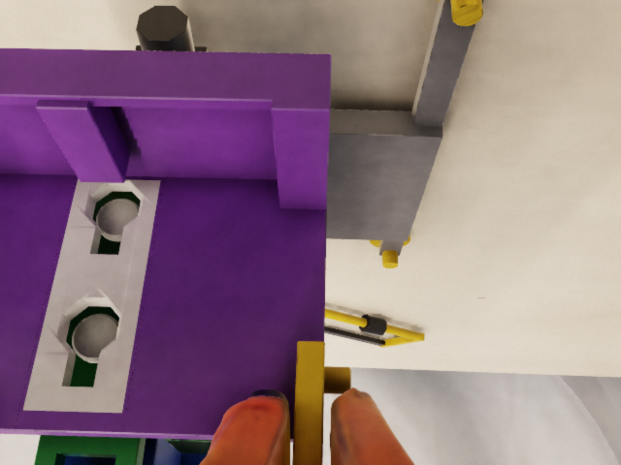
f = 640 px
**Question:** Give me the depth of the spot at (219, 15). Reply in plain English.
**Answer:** Looks like 222mm.

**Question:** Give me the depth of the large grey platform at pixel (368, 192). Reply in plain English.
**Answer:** Looks like 295mm.

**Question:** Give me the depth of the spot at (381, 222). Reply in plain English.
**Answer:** Looks like 323mm.

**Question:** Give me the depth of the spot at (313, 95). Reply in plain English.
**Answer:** Looks like 118mm.

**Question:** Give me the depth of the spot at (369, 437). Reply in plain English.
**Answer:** Looks like 95mm.

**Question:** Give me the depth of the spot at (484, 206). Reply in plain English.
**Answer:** Looks like 343mm.

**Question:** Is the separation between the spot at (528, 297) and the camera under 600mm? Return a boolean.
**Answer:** True

